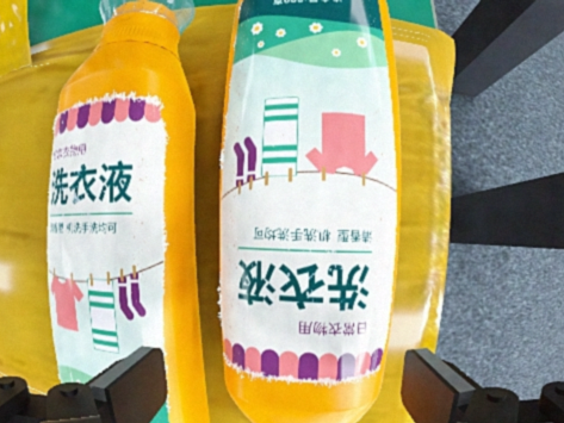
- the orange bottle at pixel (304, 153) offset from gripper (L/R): Right 8 mm
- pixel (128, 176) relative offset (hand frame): Left 67 mm, up 74 mm, forward 15 mm
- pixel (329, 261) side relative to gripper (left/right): Right
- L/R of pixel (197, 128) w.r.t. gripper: Left
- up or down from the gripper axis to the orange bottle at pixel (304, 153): Up
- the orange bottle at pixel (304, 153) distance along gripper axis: 15 mm
